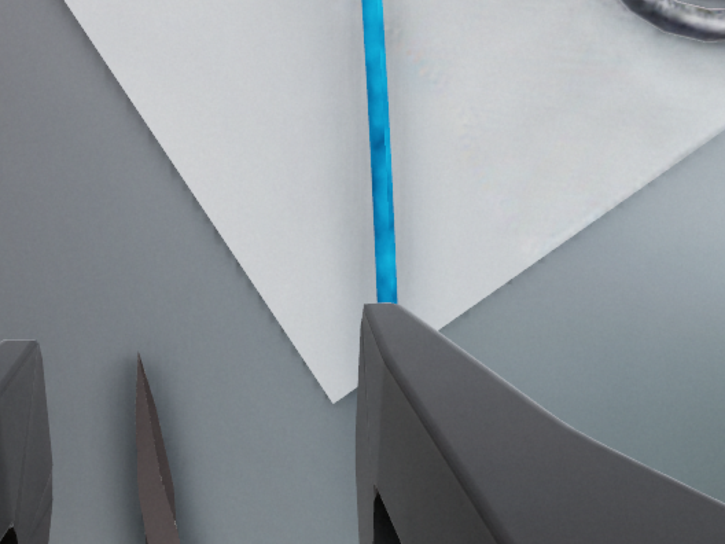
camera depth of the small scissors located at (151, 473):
18.1 cm
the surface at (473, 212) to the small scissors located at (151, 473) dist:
5.6 cm
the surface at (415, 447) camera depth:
7.2 cm
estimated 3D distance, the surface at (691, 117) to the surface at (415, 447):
12.8 cm
